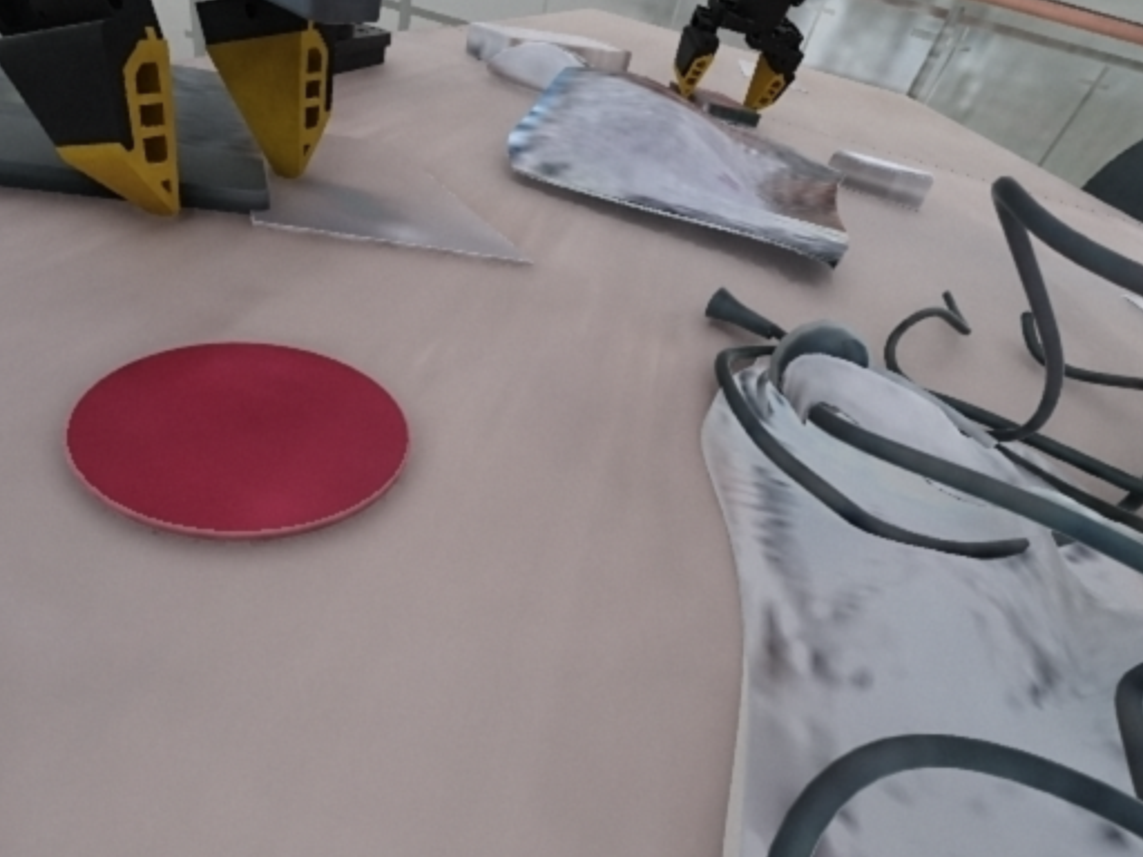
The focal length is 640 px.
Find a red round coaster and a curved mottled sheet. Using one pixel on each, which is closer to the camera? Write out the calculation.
Red round coaster: pixel (157, 422), depth ≈ 16.9 cm
Curved mottled sheet: pixel (780, 204), depth ≈ 46.6 cm
Comparison: 16.9 < 46.6
Closer: red round coaster
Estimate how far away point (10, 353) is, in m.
0.184
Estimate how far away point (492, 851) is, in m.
0.111
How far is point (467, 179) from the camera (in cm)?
39.6
